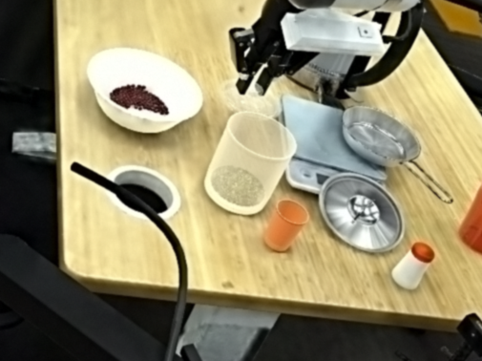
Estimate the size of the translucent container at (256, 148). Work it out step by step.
Physical size ≈ 12.7 cm
Edges: (225, 209), (270, 118)
Apparent size = √((270 − 225)² + (209 − 118)²) = 102 px
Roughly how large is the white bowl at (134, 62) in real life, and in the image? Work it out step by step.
Physical size ≈ 15.3 cm
Edges: (86, 69), (196, 113)
Apparent size = √((196 − 86)² + (113 − 69)²) = 118 px
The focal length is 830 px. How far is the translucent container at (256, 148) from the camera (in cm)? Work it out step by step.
Depth = focal length × physical size / apparent size = 830 × 12.7 / 102 = 103.3 cm
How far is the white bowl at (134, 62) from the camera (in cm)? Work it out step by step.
Depth = focal length × physical size / apparent size = 830 × 15.3 / 118 = 107.6 cm
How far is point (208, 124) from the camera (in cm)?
115.1
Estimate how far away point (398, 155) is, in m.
1.19
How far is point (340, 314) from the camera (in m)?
0.95
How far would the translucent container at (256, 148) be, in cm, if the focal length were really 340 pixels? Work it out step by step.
Depth = focal length × physical size / apparent size = 340 × 12.7 / 102 = 42.3 cm
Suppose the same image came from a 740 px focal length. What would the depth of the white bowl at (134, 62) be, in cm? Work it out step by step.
Depth = focal length × physical size / apparent size = 740 × 15.3 / 118 = 95.9 cm
